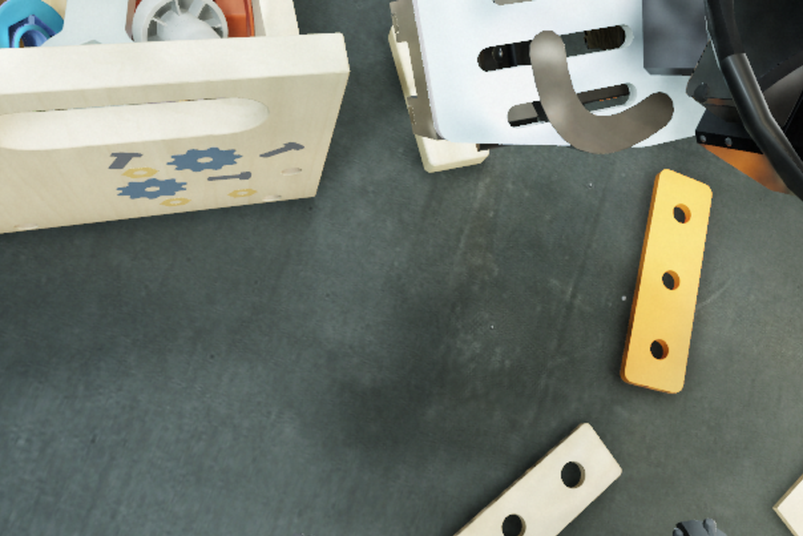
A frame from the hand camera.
[request] Compute the real length of the yellow-orange board at [677, 306].
[A] 4 in [B] 8 in [C] 1 in [D] 2 in
[reply] A
[request] Report the depth value at the wooden toolbox at [181, 146].
[A] 5 in [B] 2 in [C] 10 in
[reply] C
[request] How far from the wooden toolbox at [181, 146] is the short wooden board at [795, 518]?
[A] 5 in [B] 8 in [C] 13 in
[reply] C
[request] Please tell me the depth of the yellow-orange board at [677, 306] as seen from the camera.
[A] 45 in [B] 9 in [C] 15 in [D] 26 in
[reply] C
